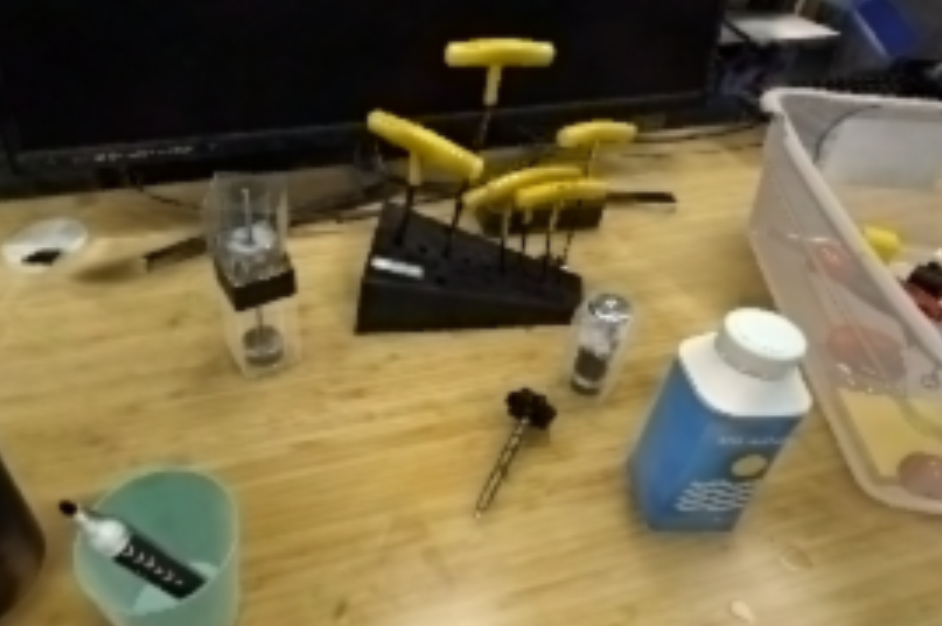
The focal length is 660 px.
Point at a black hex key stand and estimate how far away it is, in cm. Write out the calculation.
Location: (453, 295)
Endpoints: (364, 265), (562, 324)
Size in the image = √((562 - 364)² + (324 - 265)²) = 207 px
Real size ≈ 17.8 cm
Distance from the camera = focal length × real size / size in the image = 660 × 17.8 / 207 = 56.8 cm
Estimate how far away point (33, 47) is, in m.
0.552
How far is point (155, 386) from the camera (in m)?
0.498
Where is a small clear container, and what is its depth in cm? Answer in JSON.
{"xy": [600, 337], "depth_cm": 45.5}
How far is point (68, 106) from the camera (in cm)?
57.8
